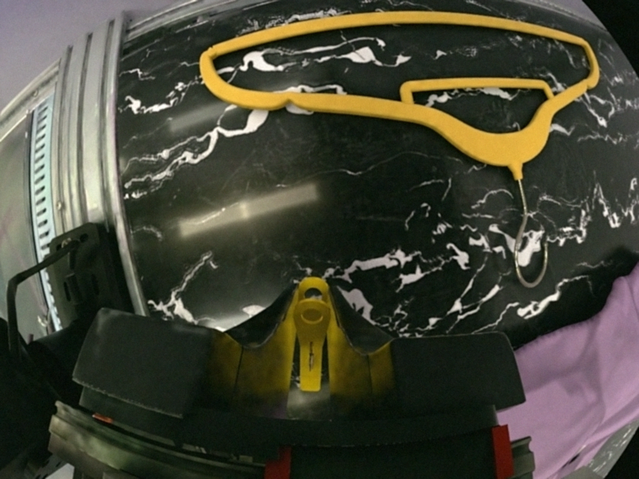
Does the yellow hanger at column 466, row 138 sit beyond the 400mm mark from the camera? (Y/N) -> N
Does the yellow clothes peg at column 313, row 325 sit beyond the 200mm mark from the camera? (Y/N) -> N
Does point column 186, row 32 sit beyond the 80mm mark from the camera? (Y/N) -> Y
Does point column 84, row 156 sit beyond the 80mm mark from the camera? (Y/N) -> Y
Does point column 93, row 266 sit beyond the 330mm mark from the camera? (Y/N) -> N
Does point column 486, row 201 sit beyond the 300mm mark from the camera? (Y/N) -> N
